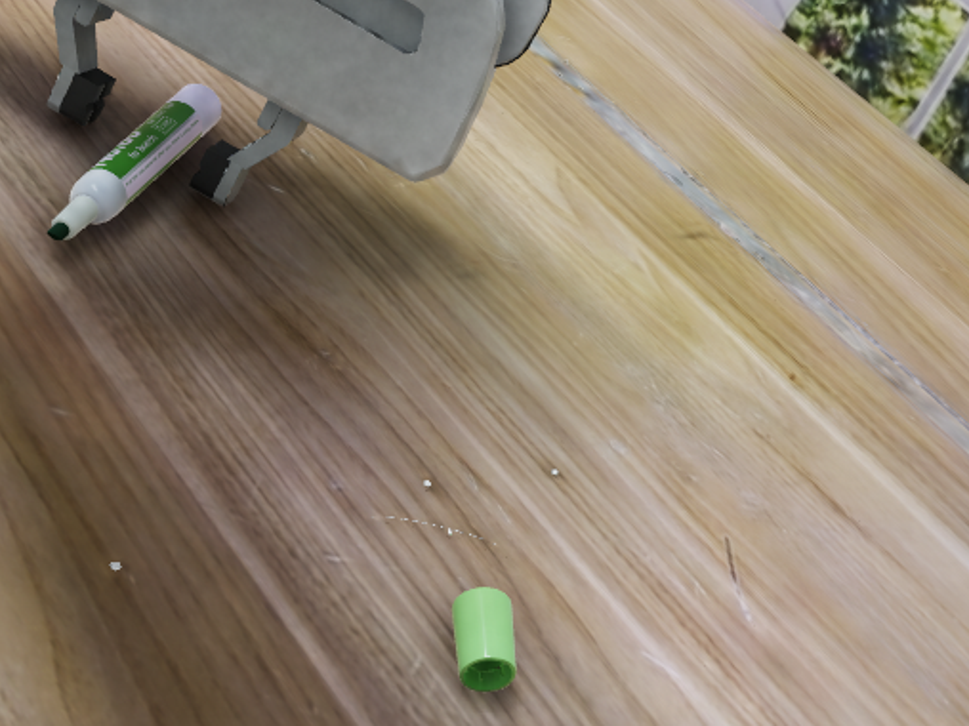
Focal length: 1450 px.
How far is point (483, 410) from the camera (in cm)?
50.7
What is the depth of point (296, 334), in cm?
49.4
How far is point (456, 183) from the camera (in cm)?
62.5
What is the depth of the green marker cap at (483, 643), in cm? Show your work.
Actual size ≈ 2.9 cm
Edges: (480, 587), (487, 691)
Apparent size = √((487 - 480)² + (691 - 587)²) = 104 px
Depth = focal length · actual size / apparent size = 1450 · 2.9 / 104 = 40.4 cm
